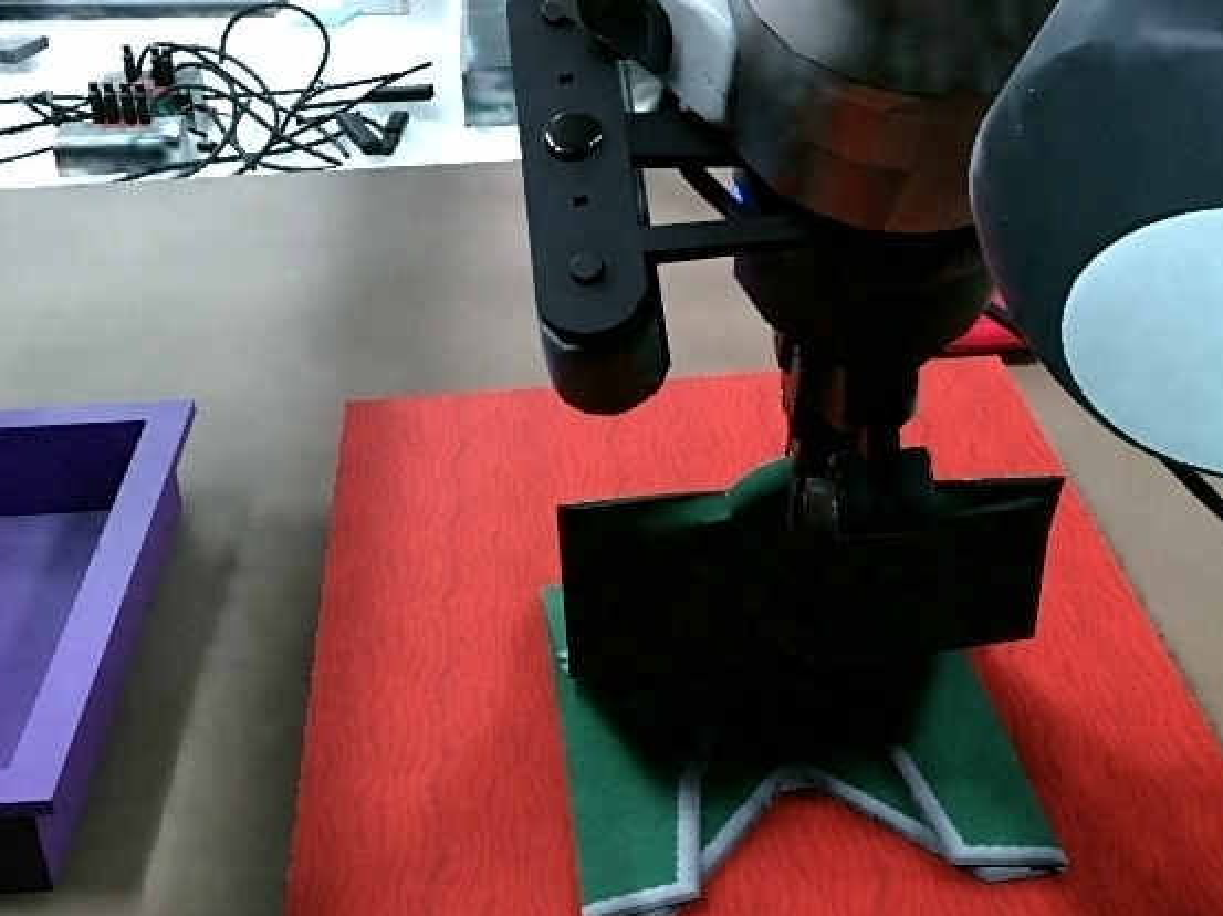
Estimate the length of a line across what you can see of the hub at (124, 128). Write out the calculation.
Actual span ~ 10.7 cm
Edges: (57, 128), (187, 128)
Span in pixels = 187 - 57 = 130 px
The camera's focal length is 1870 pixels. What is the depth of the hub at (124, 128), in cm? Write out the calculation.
Distance = focal length * actual span / span in pixels = 1870 * 10.7 / 130 = 153.9 cm
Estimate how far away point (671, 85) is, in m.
0.454
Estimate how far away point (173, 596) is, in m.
0.988
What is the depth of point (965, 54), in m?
0.389
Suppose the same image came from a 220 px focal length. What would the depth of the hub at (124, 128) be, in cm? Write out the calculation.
Distance = focal length * actual span / span in pixels = 220 * 10.7 / 130 = 18.1 cm
